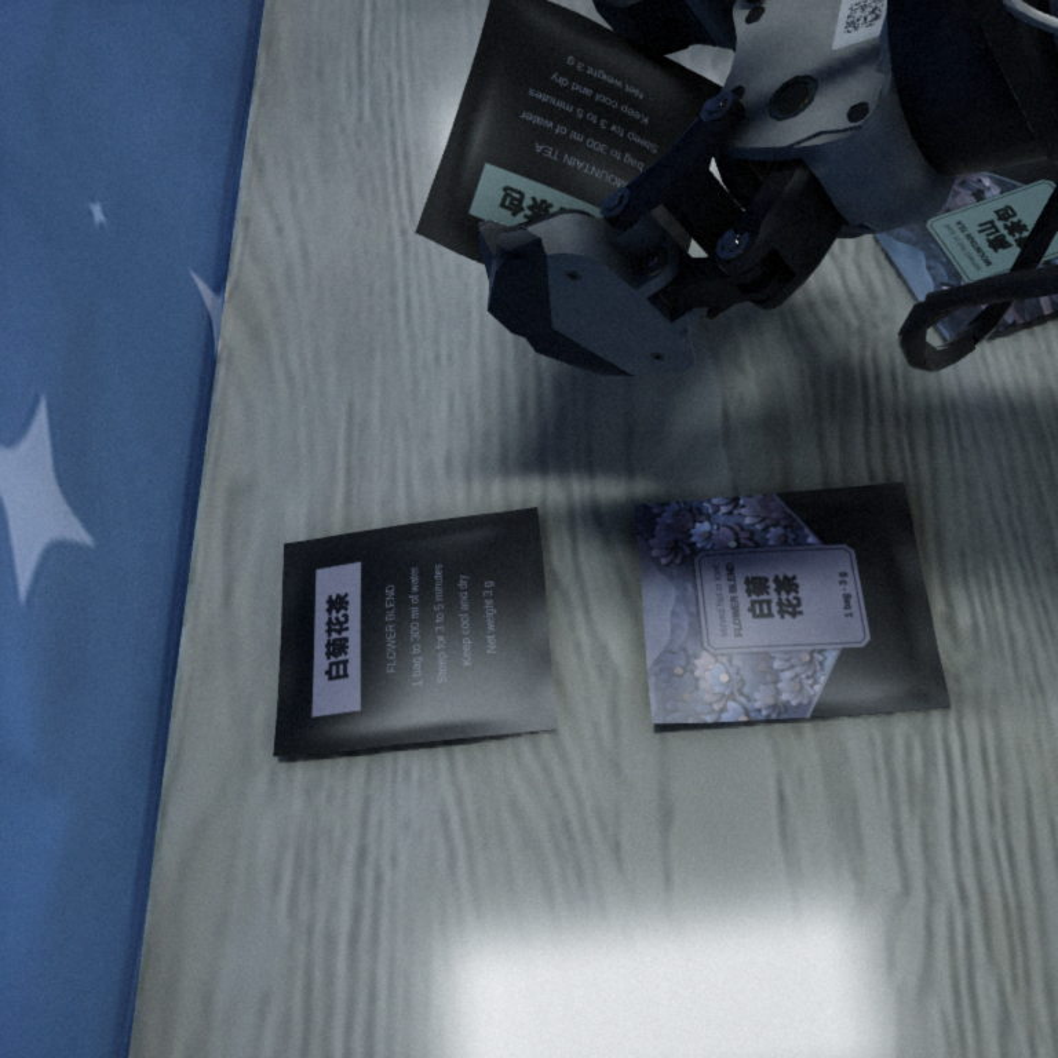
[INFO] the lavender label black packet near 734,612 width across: 89 mm
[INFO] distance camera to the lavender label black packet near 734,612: 380 mm
